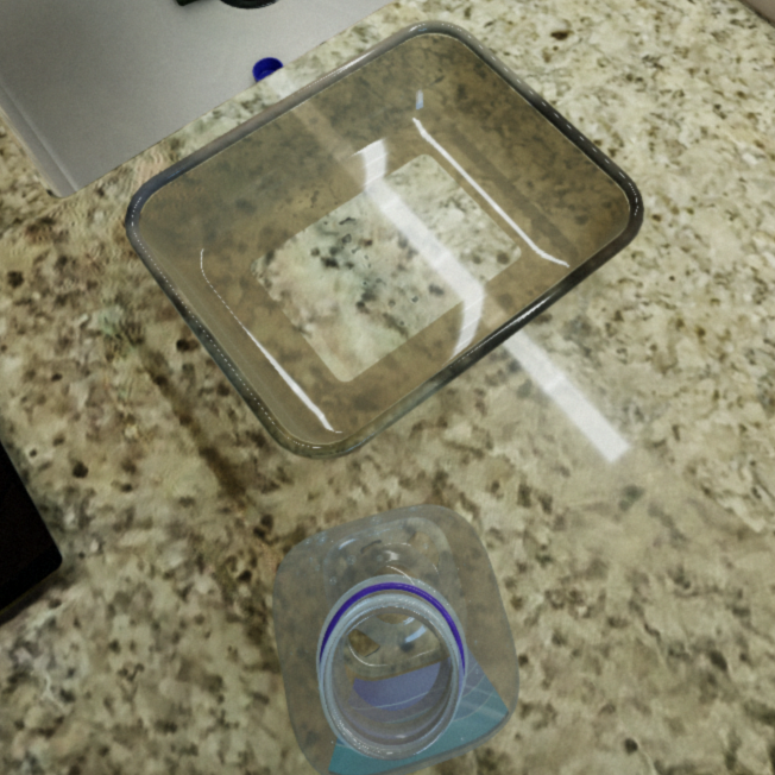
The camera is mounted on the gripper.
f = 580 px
How big is the sideways gap from the hand to the clear plastic bottle seen at (447, 692), and which way? (Unit: m)
It's 0.013 m to the right.
What's the remaining forward stroke to the clear plastic bottle seen at (447, 692)? (Unit: m)
Roughly 0.009 m.
Straight-line distance, gripper fingertips to the glass dish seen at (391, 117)? (Unit: m)
I estimate 0.326 m.
